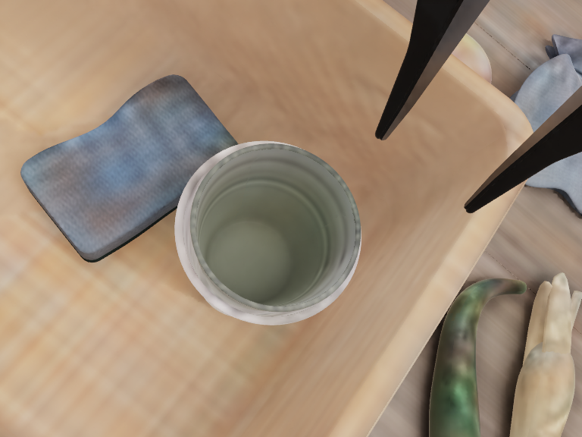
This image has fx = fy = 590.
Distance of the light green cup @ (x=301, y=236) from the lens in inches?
12.9 in.

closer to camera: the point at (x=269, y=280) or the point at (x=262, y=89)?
The point at (x=269, y=280).

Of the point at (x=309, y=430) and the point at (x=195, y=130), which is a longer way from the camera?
The point at (x=195, y=130).

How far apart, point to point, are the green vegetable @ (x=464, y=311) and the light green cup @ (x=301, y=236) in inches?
4.9 in.

